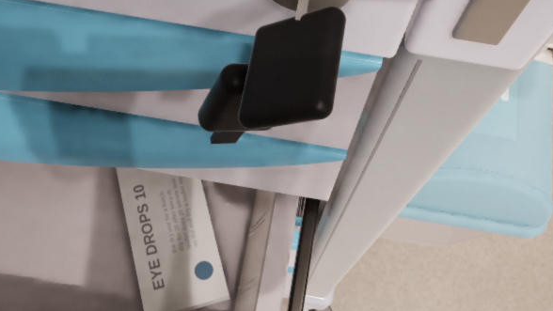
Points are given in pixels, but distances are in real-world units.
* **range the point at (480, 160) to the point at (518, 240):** 0.576 m.
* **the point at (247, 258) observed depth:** 0.390 m.
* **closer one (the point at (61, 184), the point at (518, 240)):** The point at (61, 184).
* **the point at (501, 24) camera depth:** 0.141 m.
